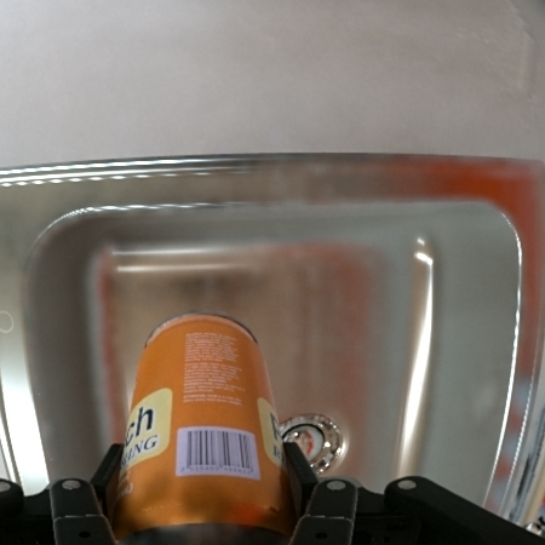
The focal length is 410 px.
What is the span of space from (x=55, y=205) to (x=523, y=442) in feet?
1.16

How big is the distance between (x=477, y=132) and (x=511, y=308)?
0.12m

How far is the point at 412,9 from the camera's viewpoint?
20.7 centimetres

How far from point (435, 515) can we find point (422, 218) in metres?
0.26

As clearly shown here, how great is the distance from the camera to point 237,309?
1.055 feet

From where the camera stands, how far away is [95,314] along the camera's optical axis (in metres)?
0.29

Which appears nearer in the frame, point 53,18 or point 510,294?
point 53,18

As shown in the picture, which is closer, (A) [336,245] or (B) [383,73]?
(B) [383,73]

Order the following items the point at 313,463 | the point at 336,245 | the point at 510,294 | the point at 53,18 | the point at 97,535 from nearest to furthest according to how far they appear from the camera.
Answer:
the point at 97,535
the point at 53,18
the point at 510,294
the point at 336,245
the point at 313,463

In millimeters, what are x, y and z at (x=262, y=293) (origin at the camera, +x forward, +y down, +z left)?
(323, 17, 8)

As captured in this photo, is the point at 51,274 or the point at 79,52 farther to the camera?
the point at 51,274

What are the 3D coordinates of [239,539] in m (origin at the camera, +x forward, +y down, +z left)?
(0.087, 0.067, 0.005)

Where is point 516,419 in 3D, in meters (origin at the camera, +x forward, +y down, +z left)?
(0.249, 0.110, -0.181)

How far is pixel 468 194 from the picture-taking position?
0.22 metres

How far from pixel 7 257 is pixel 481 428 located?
0.34 meters

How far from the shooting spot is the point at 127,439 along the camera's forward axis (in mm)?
121

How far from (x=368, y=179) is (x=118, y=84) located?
14.3cm

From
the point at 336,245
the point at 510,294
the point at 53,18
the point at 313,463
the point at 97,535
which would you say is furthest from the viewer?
the point at 313,463

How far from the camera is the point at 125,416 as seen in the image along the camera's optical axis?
0.32 meters

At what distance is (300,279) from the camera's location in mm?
328

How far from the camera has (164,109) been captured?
19.0 cm

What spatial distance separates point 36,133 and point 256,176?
12.0cm

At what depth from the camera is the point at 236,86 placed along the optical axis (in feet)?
0.64
